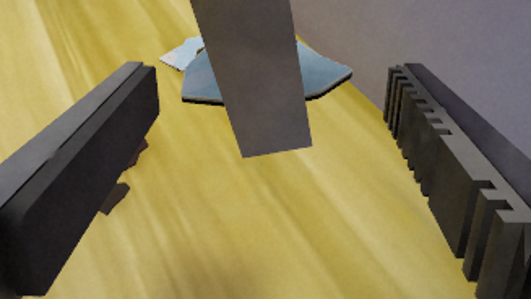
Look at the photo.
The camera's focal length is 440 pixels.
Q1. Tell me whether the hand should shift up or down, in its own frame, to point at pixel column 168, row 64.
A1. Down.

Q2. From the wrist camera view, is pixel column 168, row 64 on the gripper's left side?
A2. Yes.

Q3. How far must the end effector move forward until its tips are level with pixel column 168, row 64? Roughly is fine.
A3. Approx. 0.29 m.

